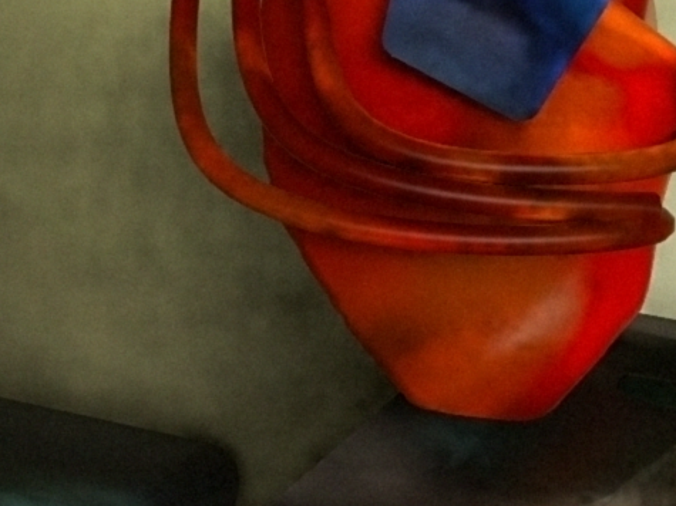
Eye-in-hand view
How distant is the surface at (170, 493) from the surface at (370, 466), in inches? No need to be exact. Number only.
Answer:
3
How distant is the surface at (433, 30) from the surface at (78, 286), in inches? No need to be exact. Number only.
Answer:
7
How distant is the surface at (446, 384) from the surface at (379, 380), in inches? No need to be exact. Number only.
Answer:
6
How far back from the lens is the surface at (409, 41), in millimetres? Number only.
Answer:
303
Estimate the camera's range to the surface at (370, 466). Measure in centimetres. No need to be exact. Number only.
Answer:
31
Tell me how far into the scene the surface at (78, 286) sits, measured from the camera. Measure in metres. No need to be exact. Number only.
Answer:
0.46
